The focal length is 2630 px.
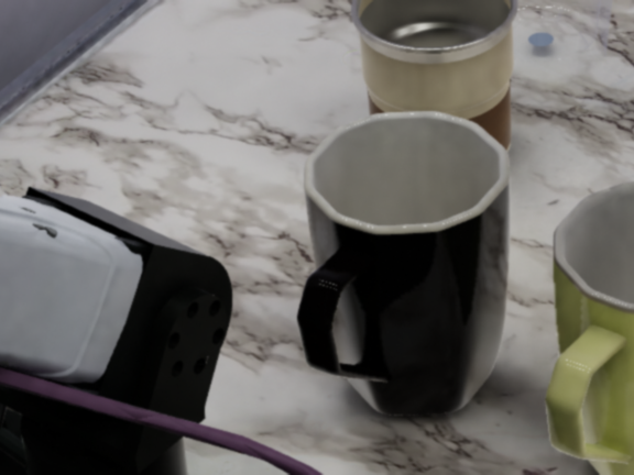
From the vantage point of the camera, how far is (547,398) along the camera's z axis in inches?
39.23

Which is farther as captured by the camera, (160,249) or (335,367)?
(335,367)

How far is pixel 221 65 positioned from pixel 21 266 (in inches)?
17.74

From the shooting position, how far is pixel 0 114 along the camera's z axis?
1.37 meters

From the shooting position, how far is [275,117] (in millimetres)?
1318

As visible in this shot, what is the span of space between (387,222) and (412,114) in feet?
0.18

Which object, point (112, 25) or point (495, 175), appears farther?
point (112, 25)

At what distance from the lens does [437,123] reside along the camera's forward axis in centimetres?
111.0

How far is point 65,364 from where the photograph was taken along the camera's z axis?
3.129 ft

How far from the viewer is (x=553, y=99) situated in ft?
4.31

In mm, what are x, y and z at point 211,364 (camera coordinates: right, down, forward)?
(-40, 49, 1008)

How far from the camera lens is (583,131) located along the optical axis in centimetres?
128.9

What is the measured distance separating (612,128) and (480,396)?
0.687ft

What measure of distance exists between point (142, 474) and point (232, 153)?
12.29 inches

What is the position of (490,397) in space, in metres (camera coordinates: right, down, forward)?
(0.075, 0.069, 1.136)

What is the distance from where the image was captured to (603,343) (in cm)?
100.3

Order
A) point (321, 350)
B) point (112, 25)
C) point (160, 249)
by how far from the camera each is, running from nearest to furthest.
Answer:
1. point (160, 249)
2. point (321, 350)
3. point (112, 25)

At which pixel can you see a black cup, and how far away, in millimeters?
[380,222], 1137 millimeters
